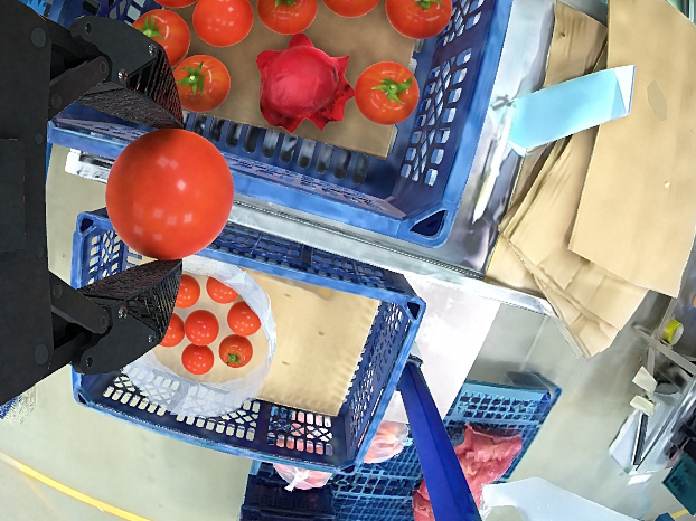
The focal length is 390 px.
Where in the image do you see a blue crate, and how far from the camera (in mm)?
(341, 435), 679 mm

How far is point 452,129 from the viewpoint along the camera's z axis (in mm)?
270

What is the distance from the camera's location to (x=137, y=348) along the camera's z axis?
12.7 centimetres

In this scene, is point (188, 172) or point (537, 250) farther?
point (537, 250)

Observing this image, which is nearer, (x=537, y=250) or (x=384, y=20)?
(x=384, y=20)

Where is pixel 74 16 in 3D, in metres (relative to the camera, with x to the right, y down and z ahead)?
(-0.215, -0.192, 0.210)

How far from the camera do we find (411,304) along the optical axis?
0.521m

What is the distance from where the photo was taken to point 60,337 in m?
0.094

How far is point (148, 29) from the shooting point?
273mm

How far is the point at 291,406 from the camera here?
2.353 feet

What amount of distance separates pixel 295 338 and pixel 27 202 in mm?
635

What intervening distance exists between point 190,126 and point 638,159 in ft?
1.807

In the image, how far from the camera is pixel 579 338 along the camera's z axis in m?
0.481

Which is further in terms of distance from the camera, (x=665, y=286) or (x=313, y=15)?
(x=665, y=286)

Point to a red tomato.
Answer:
(165, 193)

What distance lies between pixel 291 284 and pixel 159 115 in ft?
1.679

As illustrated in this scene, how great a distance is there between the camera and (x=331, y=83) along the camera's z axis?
0.322m

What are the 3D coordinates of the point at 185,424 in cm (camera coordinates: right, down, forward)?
(-26.7, 27.8, 57.2)

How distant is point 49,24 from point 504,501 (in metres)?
0.424
